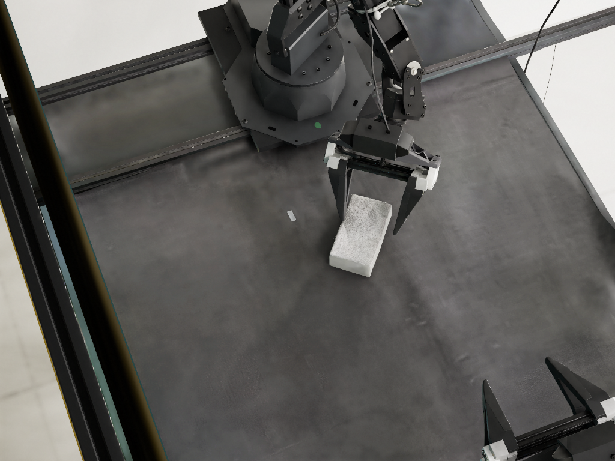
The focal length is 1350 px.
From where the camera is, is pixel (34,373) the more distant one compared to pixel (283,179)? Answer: yes
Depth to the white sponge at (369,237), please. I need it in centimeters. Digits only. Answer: 181
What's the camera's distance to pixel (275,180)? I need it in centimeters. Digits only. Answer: 189
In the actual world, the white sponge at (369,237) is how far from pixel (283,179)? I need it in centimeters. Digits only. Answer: 16
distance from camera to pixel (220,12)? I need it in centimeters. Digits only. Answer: 203
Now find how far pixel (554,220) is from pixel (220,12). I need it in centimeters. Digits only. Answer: 59
